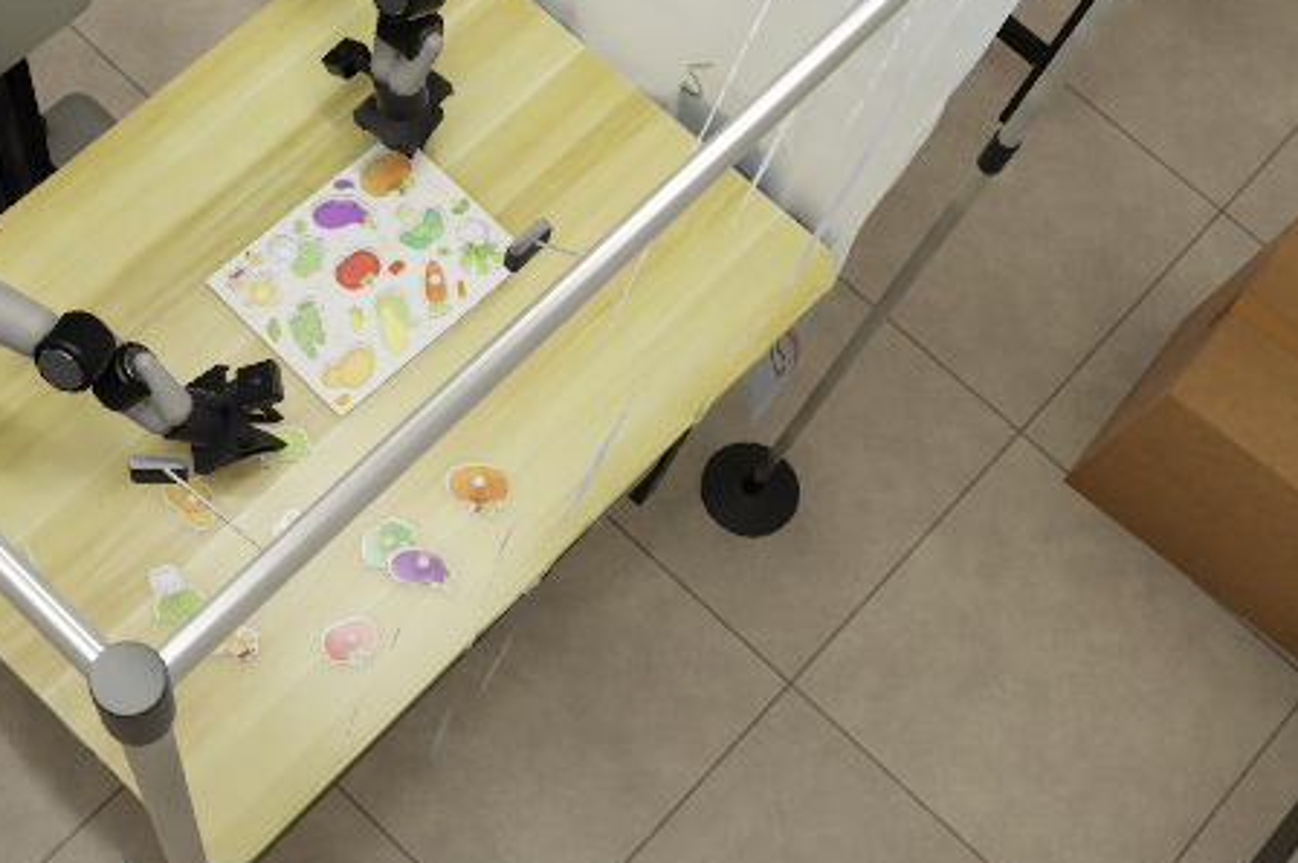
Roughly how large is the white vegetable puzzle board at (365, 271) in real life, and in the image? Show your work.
Real size ≈ 29.6 cm
Opposite edges: (272, 350), (461, 191)
Size in the image = sqrt((461 - 272)^2 + (350 - 191)^2) = 247 px
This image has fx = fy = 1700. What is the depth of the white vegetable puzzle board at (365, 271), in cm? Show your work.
Distance from the camera = focal length * real size / size in the image = 1700 * 29.6 / 247 = 203.7 cm
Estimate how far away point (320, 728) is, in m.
1.764
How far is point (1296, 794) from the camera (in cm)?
263.0
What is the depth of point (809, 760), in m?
2.576
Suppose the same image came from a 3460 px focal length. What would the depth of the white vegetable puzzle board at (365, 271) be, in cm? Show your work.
Distance from the camera = focal length * real size / size in the image = 3460 * 29.6 / 247 = 414.6 cm
